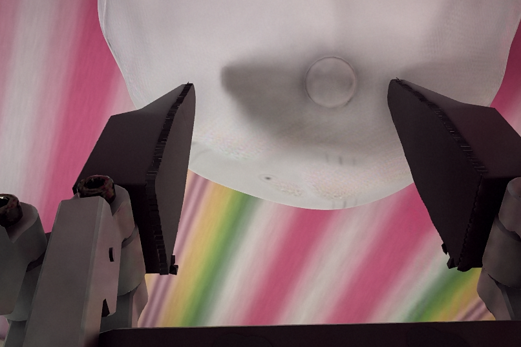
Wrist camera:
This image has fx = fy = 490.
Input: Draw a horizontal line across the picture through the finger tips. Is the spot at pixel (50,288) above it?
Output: no
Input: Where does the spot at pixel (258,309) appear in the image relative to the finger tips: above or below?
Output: below
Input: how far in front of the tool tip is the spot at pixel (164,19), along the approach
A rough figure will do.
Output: approximately 1 in
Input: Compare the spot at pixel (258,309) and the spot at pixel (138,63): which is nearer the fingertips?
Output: the spot at pixel (138,63)
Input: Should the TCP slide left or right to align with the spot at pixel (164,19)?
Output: left
